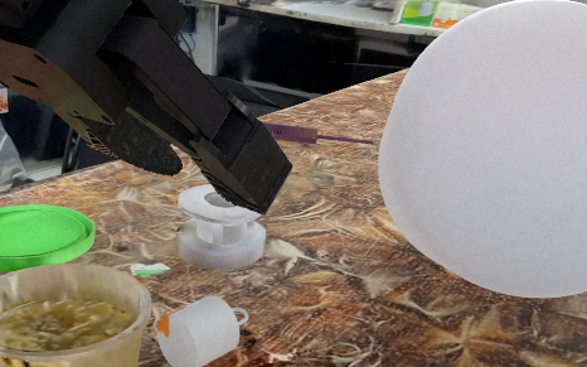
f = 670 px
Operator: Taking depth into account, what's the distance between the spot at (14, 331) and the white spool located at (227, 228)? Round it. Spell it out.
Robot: thirteen centimetres
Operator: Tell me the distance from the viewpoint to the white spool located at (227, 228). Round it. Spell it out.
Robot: thirty-seven centimetres
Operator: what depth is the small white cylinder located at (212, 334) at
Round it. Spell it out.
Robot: twenty-seven centimetres
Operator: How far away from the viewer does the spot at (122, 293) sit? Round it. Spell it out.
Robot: twenty-nine centimetres
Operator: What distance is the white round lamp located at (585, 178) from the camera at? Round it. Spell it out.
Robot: twenty-six centimetres
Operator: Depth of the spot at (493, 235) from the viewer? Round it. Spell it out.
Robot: twenty-six centimetres
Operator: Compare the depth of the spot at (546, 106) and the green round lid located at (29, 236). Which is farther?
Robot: the green round lid located at (29, 236)
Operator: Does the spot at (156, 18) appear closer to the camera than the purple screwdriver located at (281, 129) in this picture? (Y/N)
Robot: Y
